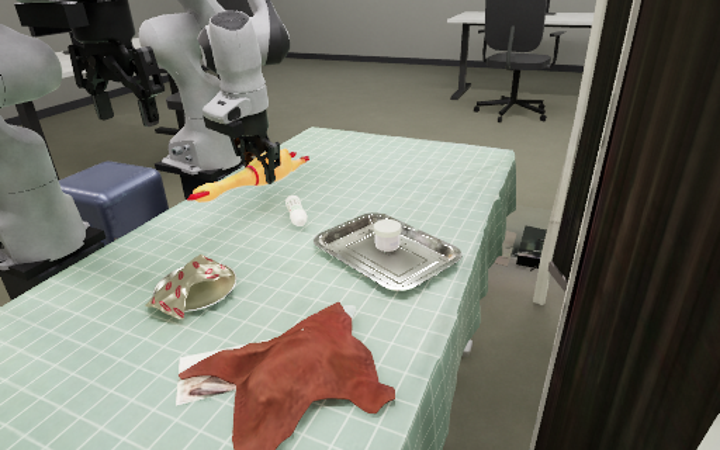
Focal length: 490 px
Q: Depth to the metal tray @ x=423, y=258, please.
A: 36.0 inches
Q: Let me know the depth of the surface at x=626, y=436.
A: 31.5 inches
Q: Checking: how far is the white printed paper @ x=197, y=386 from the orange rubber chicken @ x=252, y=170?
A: 20.4 inches
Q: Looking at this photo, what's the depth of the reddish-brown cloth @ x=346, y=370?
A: 25.2 inches
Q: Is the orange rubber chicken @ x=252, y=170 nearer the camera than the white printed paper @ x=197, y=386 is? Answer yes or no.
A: no
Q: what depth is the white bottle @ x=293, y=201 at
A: 42.4 inches
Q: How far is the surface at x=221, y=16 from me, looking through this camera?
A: 34.8 inches
